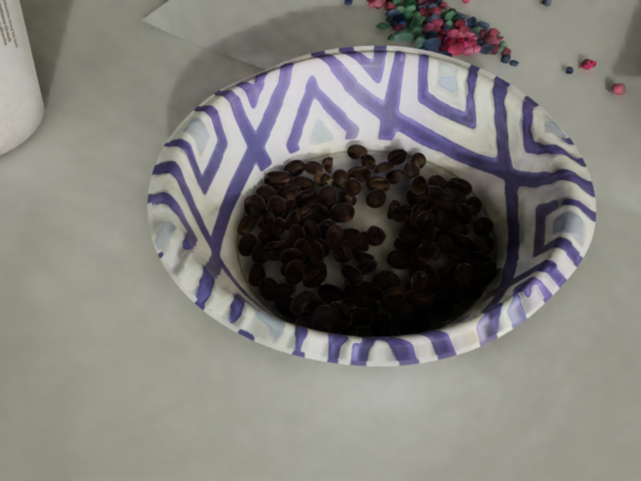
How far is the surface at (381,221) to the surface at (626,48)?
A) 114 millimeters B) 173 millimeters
B) 173 millimeters
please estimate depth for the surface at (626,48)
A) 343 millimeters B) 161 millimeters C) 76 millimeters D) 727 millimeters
A) 343 millimeters
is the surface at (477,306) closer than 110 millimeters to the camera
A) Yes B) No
B) No
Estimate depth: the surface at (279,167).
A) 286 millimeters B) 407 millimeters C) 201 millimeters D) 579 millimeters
A) 286 millimeters
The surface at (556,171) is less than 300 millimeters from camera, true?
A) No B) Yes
B) Yes
